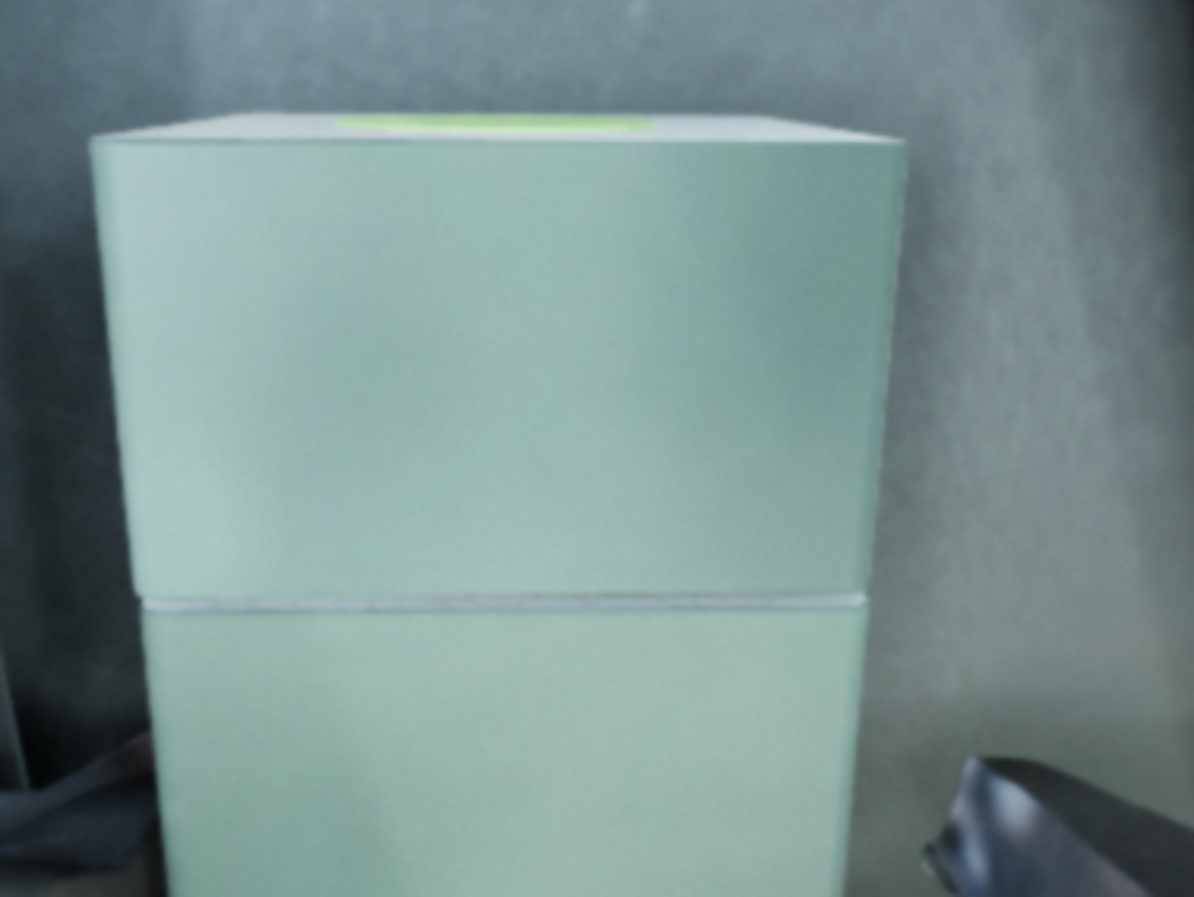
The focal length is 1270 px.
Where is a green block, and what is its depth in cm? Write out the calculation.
Location: (320, 797)
Endpoints: (158, 789), (852, 785)
Apparent span = √((852 - 158)² + (789 - 785)²) = 694 px
True span ≈ 3.6 cm
Distance = focal length × true span / apparent span = 1270 × 3.6 / 694 = 6.6 cm
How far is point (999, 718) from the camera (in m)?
0.107
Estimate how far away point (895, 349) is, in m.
0.097
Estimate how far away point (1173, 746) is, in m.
0.108
